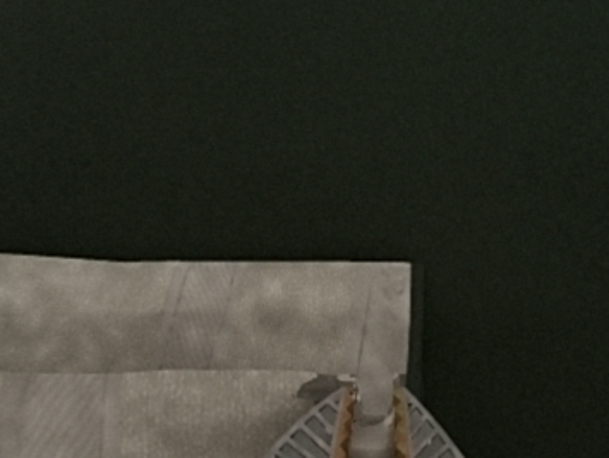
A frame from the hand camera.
<question>In terms of depth, which comes first from the camera: the point at (165, 66) or the point at (225, 249)?</question>
<answer>point at (225, 249)</answer>
<question>Please estimate how far the point at (165, 66) lies from the point at (602, 43). Use centimetres. No need to be exact.</question>
<answer>19</answer>
<question>How far off is the point at (594, 117) from whoever took this picture in centimetres? No need to be exact.</question>
<answer>18</answer>
<question>distance from camera to the point at (383, 388) in centimetres? No need to be exact.</question>
<answer>15</answer>
<question>Estimate the real-world distance between the point at (594, 117) and the point at (383, 388). Use centimetres. No need to be exact.</question>
<answer>13</answer>
<question>Estimate depth: the point at (602, 43). Use centimetres. No need to be exact.</question>
<answer>19</answer>
